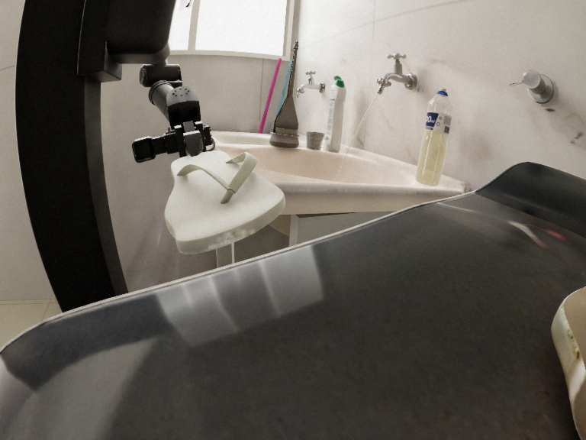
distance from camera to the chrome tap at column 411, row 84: 62.9 cm
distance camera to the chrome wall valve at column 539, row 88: 29.3 cm
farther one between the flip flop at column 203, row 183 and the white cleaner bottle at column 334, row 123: The white cleaner bottle
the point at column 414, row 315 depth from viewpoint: 10.6 cm
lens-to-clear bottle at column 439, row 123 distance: 50.1 cm
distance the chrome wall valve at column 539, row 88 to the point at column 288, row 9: 130.5 cm
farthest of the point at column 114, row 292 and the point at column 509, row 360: The point at column 114, row 292
